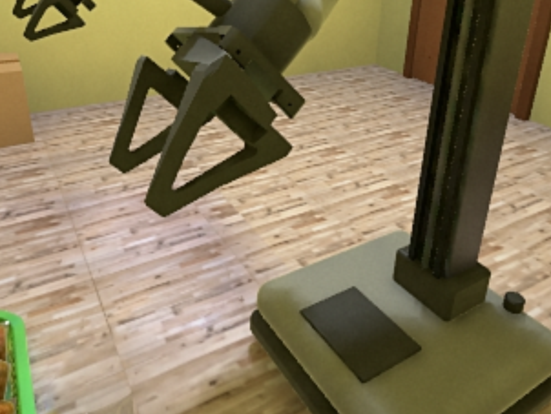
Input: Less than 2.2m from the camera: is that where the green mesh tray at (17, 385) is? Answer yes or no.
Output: yes
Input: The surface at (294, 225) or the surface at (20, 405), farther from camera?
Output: surface at (294, 225)
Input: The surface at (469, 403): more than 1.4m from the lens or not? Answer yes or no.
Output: no
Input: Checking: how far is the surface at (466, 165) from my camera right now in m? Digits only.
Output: 0.892
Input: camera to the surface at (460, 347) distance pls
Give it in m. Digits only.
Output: 0.995
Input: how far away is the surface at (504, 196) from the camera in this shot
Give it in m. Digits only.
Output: 1.876
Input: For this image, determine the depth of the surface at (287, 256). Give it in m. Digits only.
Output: 1.532
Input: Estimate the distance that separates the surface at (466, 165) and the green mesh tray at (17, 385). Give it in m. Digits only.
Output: 0.983
